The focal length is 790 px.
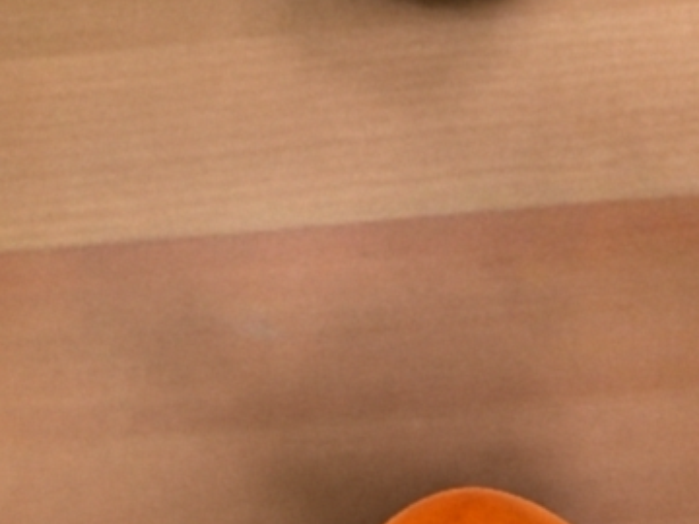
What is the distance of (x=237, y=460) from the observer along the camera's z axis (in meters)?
0.18

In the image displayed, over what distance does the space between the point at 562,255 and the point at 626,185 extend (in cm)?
2.2

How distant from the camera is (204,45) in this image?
185 millimetres

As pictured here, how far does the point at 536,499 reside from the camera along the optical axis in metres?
0.18

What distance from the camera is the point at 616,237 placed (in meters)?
0.18

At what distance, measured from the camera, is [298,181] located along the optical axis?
0.601 feet

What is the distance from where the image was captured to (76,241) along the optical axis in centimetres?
18.8

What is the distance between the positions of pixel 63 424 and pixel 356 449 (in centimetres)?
6.5

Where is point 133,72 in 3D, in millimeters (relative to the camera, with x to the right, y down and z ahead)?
(-50, -45, 187)

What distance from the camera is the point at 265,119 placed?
18.4 centimetres

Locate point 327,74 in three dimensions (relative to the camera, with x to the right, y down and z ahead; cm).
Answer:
(-0.5, -4.4, 18.2)

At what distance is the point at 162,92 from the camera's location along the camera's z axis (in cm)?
18.6

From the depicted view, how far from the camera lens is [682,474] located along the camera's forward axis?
17.5 cm

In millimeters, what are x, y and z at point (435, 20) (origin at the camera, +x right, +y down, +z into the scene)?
(20, -57, 180)

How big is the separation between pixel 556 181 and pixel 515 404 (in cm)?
5.1

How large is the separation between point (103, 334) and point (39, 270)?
0.068ft
